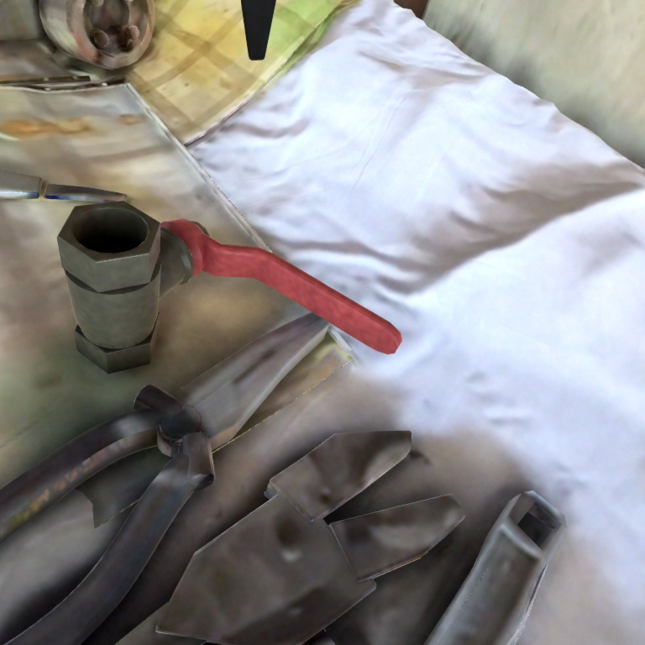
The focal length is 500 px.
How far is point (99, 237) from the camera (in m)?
0.16
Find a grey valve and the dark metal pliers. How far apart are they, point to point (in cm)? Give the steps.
Grey valve: at (117, 255), depth: about 14.1 cm
Dark metal pliers: at (251, 580), depth: about 13.4 cm
Gap across the image: about 9.5 cm
Depth gap = 14.1 - 13.4 = 0.7 cm
Total distance = sqrt(gap across the image^2 + depth gap^2) = sqrt(9.5^2 + 0.7^2) = 9.5 cm
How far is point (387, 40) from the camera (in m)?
0.28
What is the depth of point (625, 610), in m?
0.16
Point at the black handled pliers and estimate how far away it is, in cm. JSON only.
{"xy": [170, 427], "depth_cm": 15.3}
